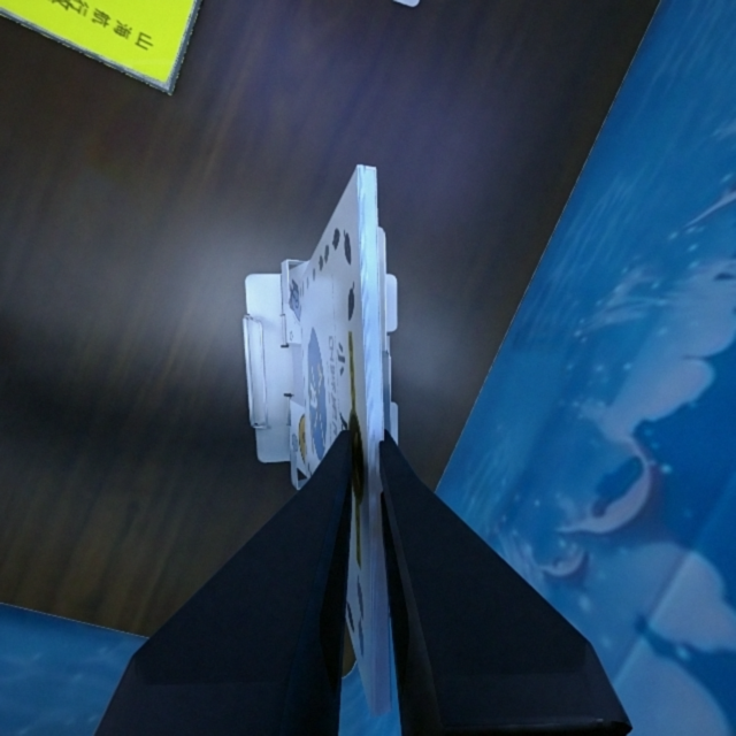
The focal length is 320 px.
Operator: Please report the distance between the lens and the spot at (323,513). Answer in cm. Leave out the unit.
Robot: 6.1
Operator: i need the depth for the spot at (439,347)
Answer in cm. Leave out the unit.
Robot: 37.3
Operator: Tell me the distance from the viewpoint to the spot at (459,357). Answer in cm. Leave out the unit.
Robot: 37.7
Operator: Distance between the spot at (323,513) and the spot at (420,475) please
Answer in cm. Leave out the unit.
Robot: 35.1
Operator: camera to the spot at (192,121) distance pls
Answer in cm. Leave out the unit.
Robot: 31.4
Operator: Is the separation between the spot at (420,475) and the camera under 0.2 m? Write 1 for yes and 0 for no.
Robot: 0
